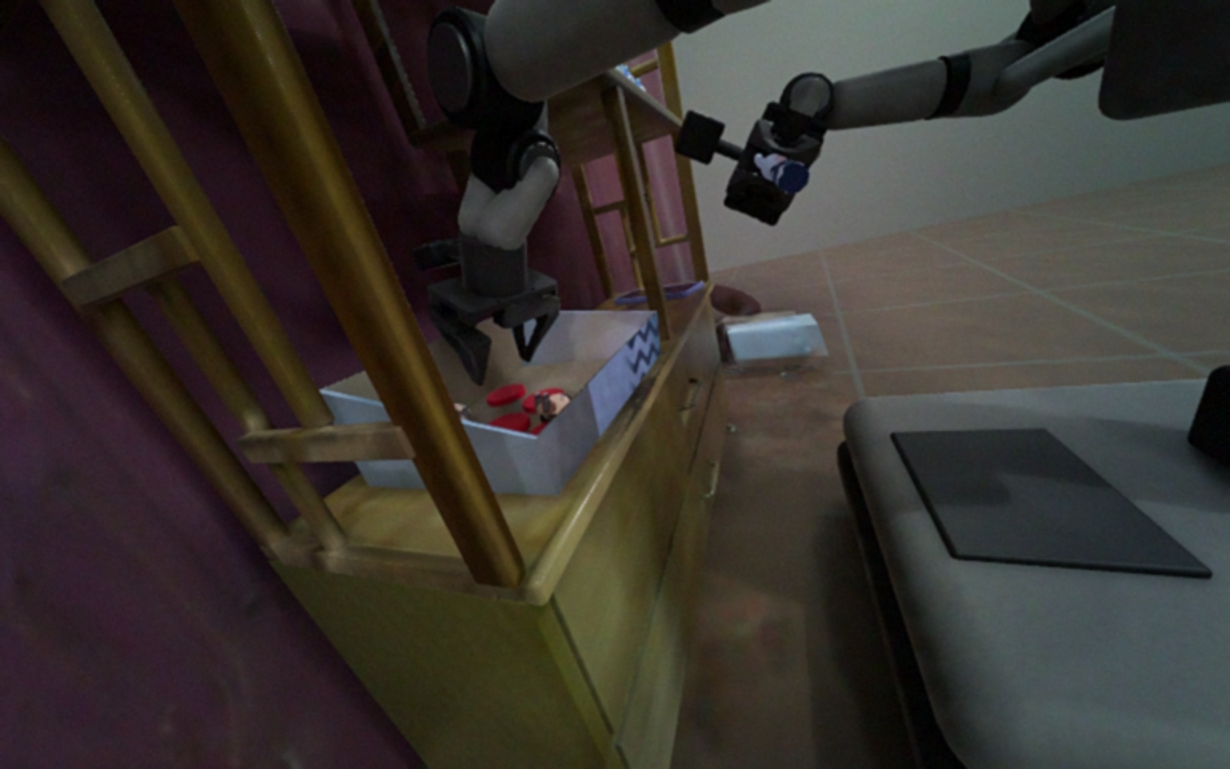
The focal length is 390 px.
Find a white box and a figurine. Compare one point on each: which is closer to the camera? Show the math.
White box: at (747, 346), depth ≈ 126.7 cm
Figurine: at (774, 172), depth ≈ 32.9 cm
Comparison: 32.9 < 126.7
Answer: figurine
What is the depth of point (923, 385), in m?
0.950
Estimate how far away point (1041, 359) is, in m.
0.932
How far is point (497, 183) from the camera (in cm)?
30.9
